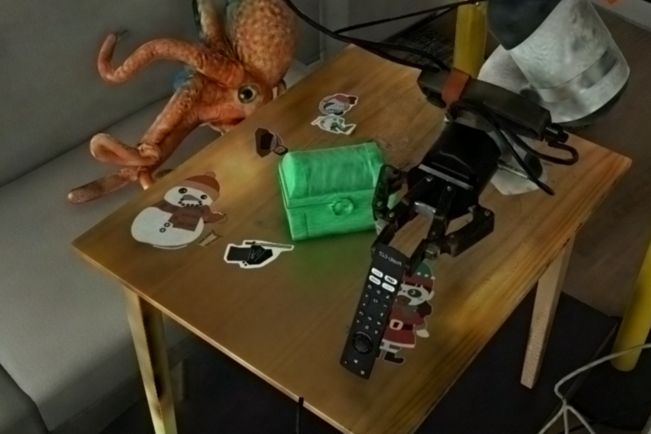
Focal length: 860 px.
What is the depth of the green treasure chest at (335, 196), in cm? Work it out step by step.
Physical size ≈ 11.4 cm
Edges: (329, 148), (341, 233)
Size in pixels = sqrt((341 - 329)^2 + (233 - 148)^2) = 86 px
Distance = focal length * physical size / size in pixels = 860 * 11.4 / 86 = 114.0 cm
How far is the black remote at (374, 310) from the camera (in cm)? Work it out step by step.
Physical size ≈ 3.8 cm
Edges: (357, 305), (390, 316)
Size in pixels = sqrt((390 - 357)^2 + (316 - 305)^2) = 35 px
Distance = focal length * physical size / size in pixels = 860 * 3.8 / 35 = 93.4 cm
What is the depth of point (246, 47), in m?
1.97
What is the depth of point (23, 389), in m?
1.56
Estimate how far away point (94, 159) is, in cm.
200.4
